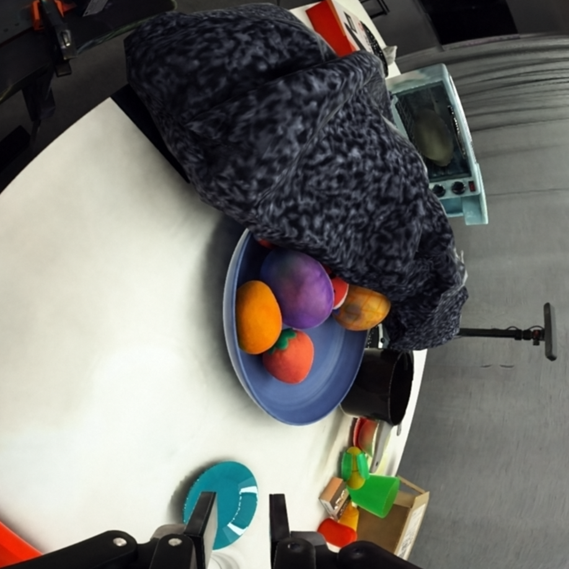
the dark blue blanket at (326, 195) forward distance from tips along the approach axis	9.8 cm
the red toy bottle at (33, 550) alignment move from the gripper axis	left by 15.1 cm and down by 8.1 cm
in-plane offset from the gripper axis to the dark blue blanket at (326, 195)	right by 5.9 cm and up by 19.1 cm
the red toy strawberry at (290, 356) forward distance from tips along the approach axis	14.3 cm
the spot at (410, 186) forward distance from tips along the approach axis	10.1 cm
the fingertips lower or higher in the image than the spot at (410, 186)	lower
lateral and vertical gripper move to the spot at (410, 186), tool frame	right by 13.9 cm and up by 20.7 cm
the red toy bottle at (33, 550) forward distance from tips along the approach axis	0.9 cm
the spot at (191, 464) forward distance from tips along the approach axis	13.1 cm
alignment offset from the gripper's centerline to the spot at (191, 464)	left by 5.7 cm and down by 4.0 cm
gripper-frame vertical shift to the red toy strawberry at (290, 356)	up by 6.1 cm
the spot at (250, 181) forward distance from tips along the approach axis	4.3 cm
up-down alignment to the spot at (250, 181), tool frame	up by 17.2 cm
